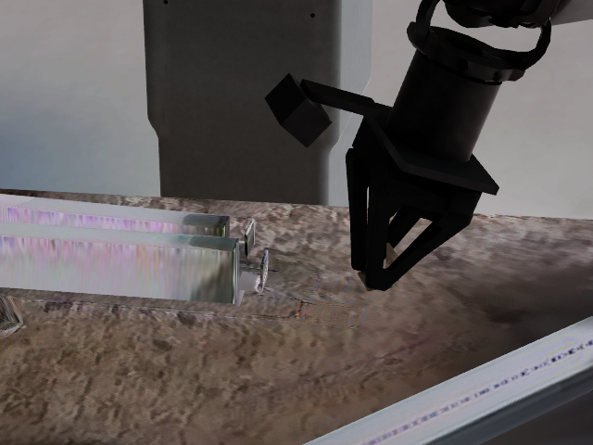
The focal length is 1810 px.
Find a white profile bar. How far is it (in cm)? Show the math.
Pixel: (144, 259)
Opposite edges: (130, 296), (135, 230)
Span in the image = sqrt((135 - 130)^2 + (296 - 230)^2) = 66 px
Real span ≈ 4.9 cm
Depth = focal length * real span / span in the image = 1810 * 4.9 / 66 = 134.4 cm
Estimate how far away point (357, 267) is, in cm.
118.1
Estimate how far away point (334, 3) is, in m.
1.592
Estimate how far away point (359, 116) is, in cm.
179.3
